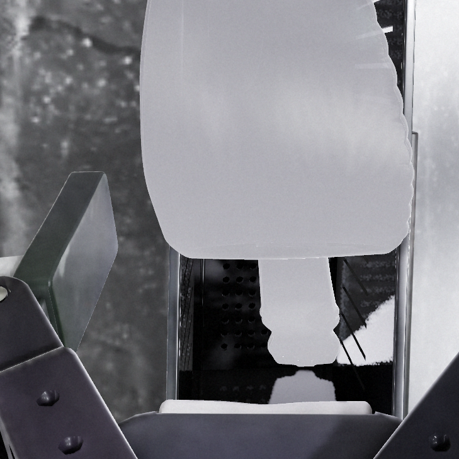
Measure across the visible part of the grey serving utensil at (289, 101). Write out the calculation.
Actual size ≈ 5.0 cm
Edges: (140, 128), (396, 83)
Apparent size = √((396 - 140)² + (128 - 83)²) = 260 px
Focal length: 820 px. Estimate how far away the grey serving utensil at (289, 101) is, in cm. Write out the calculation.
Distance from the camera = focal length × actual size / apparent size = 820 × 5.0 / 260 = 15.8 cm
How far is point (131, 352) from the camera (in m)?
0.311
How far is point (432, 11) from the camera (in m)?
0.325
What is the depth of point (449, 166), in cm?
33.0
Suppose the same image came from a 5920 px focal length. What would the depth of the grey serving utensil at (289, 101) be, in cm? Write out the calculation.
Distance from the camera = focal length × actual size / apparent size = 5920 × 5.0 / 260 = 113.8 cm
